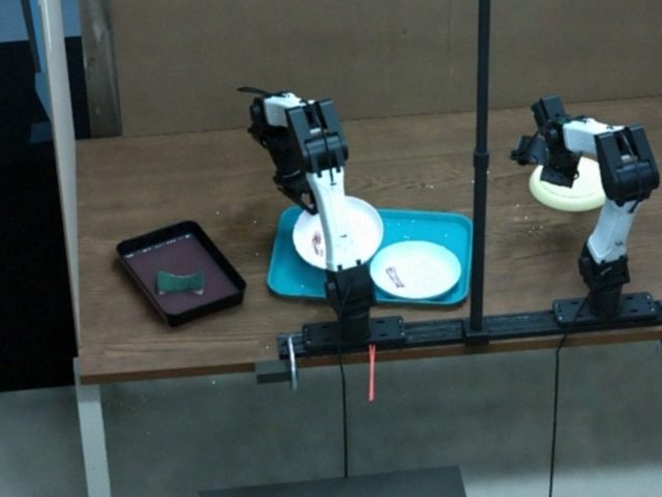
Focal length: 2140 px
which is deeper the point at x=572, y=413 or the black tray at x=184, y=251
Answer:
the point at x=572, y=413
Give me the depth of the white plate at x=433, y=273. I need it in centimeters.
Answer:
around 437 centimeters
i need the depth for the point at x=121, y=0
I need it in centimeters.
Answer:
around 456 centimeters
